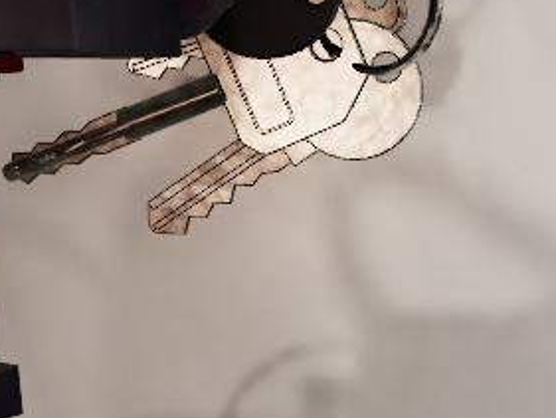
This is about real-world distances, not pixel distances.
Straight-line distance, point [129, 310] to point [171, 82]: 5.0 cm.
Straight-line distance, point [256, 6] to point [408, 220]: 6.5 cm.
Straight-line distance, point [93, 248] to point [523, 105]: 9.5 cm.
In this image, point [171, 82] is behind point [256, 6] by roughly 4.8 cm.
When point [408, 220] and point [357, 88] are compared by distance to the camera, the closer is point [357, 88].
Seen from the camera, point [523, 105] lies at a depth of 21.3 cm.
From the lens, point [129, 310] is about 23.5 cm away.
